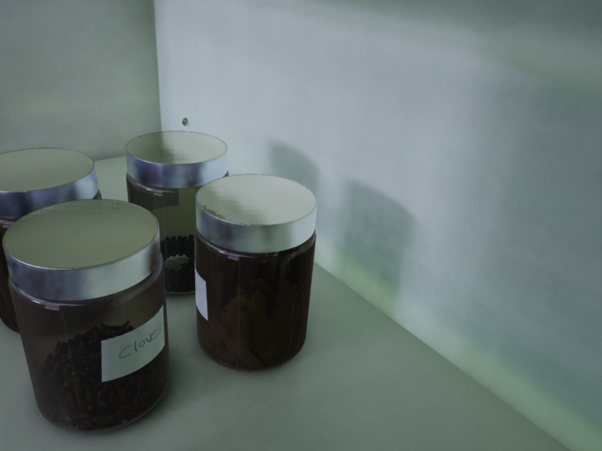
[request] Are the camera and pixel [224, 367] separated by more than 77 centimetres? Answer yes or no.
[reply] no
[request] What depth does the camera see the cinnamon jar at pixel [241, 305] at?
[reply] 31.4 centimetres
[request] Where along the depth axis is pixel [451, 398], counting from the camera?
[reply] 33.7 centimetres
